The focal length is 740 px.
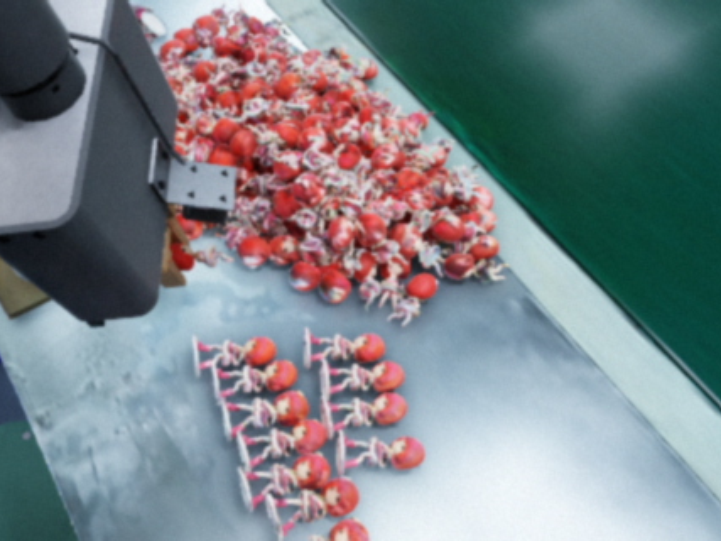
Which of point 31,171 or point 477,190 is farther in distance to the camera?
point 477,190

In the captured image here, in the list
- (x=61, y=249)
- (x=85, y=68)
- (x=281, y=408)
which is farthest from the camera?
(x=281, y=408)

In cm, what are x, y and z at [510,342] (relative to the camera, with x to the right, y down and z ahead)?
(9.8, 4.7, 48.1)

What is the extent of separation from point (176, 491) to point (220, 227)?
18.6cm

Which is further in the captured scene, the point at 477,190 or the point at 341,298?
the point at 477,190

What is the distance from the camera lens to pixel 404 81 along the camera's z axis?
0.610 m

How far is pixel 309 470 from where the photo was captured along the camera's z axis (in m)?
0.415

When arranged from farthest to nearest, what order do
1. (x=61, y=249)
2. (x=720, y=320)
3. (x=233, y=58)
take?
(x=233, y=58) → (x=720, y=320) → (x=61, y=249)

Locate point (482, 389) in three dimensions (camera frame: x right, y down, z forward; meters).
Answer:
(0.076, 0.075, 0.462)

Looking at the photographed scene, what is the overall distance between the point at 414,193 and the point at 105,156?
0.235 m

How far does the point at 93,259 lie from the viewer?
0.304 m

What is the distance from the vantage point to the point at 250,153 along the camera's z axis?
1.613 feet

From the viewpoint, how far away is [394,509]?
42.1cm

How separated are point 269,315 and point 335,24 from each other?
290mm

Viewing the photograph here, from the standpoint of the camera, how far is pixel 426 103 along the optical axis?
597 millimetres

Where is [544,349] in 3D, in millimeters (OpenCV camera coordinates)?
(119, 51, 479)

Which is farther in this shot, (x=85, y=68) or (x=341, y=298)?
(x=341, y=298)

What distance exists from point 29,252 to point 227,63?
0.307 m

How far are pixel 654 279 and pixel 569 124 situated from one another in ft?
0.490

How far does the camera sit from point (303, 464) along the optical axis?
41.7cm

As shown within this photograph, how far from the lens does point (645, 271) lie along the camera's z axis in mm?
516

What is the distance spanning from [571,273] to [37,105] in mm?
355

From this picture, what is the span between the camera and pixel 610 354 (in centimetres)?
47.7
